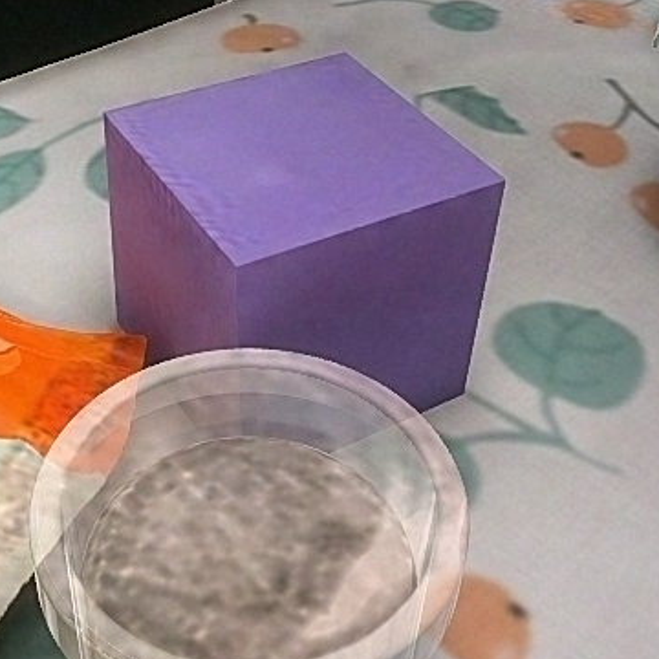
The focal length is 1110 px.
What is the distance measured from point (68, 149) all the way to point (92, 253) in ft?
0.14

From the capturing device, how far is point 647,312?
0.790 feet

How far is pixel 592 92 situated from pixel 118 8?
0.24 m

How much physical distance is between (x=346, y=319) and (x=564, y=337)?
0.218ft

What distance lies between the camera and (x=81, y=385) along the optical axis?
196mm

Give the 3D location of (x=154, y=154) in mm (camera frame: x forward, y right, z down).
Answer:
(184, -29, -29)

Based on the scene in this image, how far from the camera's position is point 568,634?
0.18 meters

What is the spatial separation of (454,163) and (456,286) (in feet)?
0.07

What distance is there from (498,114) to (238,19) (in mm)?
91

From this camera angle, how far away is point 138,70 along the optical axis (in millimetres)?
304

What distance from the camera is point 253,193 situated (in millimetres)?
178

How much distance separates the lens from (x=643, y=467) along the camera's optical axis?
20.8 centimetres

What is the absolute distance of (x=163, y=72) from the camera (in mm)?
303

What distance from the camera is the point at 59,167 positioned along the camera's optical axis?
0.27 m

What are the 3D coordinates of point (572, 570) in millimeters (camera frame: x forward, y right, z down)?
(190, 40, 40)

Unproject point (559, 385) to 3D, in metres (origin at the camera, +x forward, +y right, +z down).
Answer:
(0.222, 0.045, 0.011)

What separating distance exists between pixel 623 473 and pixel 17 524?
0.11m

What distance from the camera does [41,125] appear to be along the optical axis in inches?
10.97
